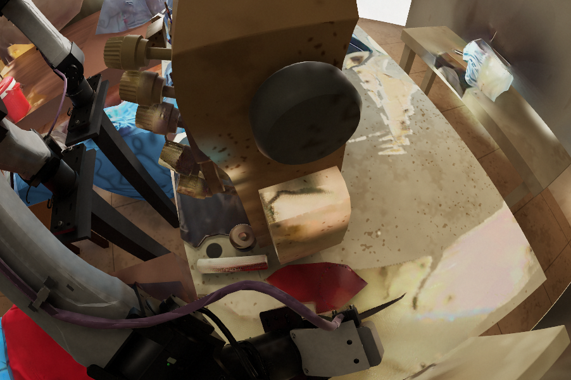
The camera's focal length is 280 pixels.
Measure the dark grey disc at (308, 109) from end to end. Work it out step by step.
Actual size ≈ 6.9 cm
Edge pixels: (254, 139), (353, 85)
Size in pixels = sqrt((353 - 254)^2 + (139 - 85)^2) = 113 px
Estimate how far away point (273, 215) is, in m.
0.258
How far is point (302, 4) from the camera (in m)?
0.147
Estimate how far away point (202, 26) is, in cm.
13.5
